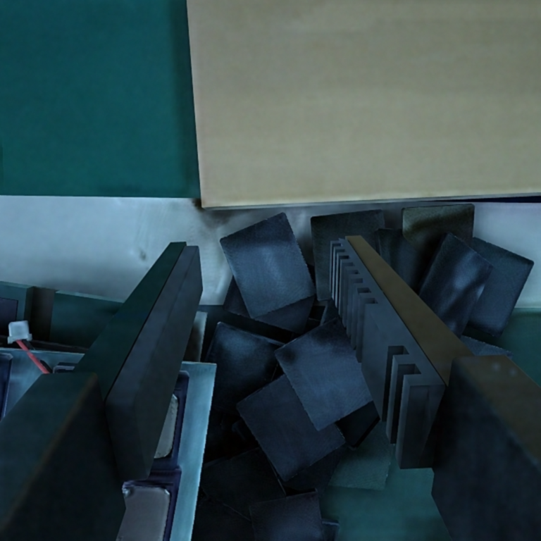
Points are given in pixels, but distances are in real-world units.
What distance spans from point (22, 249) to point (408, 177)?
140 millimetres

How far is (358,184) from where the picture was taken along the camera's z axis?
14.1cm

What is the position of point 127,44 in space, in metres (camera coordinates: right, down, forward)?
(-0.050, -0.080, 0.146)

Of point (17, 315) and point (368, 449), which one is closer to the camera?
point (17, 315)

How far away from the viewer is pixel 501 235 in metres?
0.155

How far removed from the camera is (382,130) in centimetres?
14.0

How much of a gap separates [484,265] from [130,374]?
13.8 centimetres

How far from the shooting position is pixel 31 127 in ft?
0.485

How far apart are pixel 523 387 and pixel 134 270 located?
0.136m

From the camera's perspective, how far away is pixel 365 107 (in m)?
0.139

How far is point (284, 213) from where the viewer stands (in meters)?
0.147

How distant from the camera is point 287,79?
0.138 m

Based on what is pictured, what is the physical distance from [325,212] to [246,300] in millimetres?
43

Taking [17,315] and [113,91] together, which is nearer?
[17,315]

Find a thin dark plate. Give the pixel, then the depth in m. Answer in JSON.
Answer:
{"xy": [268, 268], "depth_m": 0.147}

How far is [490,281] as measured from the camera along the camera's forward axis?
0.503 feet

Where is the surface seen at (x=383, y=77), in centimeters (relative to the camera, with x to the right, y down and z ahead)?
(3.8, -6.4, 13.9)
